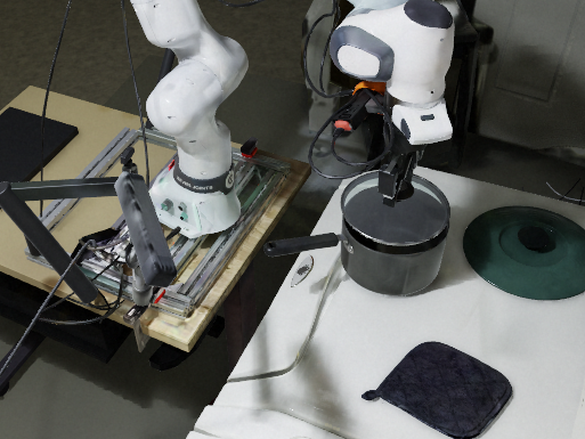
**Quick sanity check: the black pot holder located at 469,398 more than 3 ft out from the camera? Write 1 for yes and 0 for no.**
1

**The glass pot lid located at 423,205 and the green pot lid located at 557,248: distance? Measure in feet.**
About 1.0 ft.

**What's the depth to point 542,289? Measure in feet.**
Roughly 4.7 ft from the viewpoint.

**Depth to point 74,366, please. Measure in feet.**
It's 7.7 ft away.

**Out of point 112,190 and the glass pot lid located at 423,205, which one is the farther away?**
The glass pot lid located at 423,205 is more distant.

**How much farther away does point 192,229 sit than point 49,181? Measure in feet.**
1.6 ft farther.

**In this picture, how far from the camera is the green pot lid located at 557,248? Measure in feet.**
It's about 4.9 ft away.

